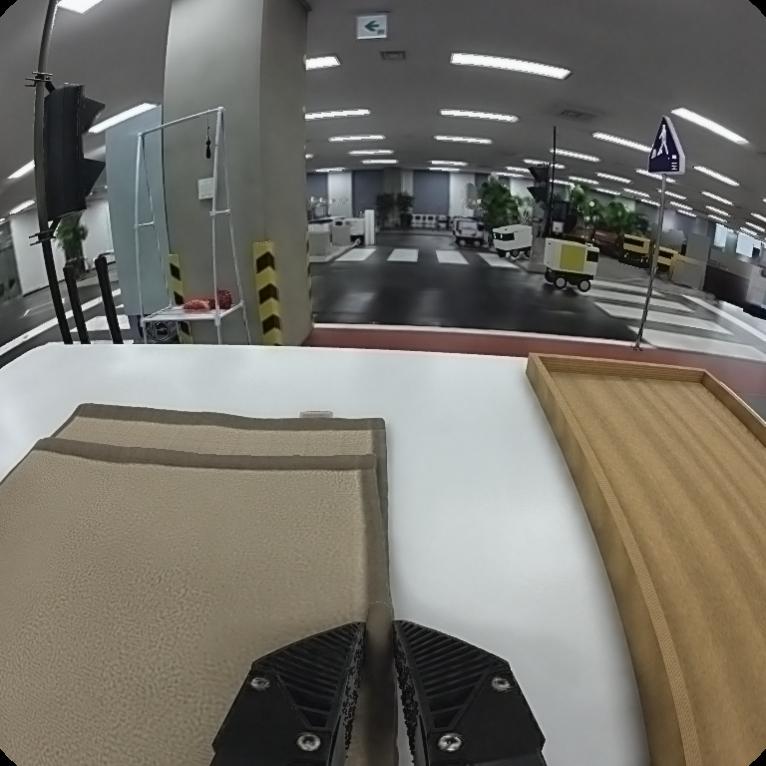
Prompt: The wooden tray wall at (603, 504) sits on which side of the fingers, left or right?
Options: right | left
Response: right

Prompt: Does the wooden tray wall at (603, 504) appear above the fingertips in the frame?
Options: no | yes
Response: yes

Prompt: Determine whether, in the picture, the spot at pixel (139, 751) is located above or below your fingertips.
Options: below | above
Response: below

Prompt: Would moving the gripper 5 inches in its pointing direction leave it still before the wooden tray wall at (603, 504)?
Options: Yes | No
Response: No

